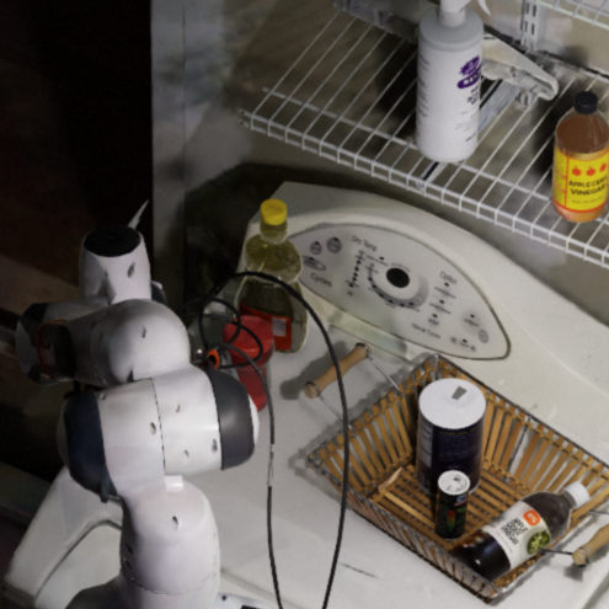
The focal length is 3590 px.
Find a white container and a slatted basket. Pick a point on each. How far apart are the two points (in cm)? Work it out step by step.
White container: at (452, 53), depth ≈ 444.3 cm
Slatted basket: at (480, 516), depth ≈ 459.5 cm
Gap in the image plane ≈ 57.5 cm
Depth gap = 459.5 − 444.3 = 15.2 cm
Distance = √(gap in the image plane² + depth gap²) = √(57.5² + 15.2²) = 59.5 cm
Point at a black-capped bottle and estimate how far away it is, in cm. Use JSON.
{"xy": [578, 202], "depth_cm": 449.2}
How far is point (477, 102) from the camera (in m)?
4.539
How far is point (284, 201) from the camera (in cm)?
483.6
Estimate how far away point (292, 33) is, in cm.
498.2
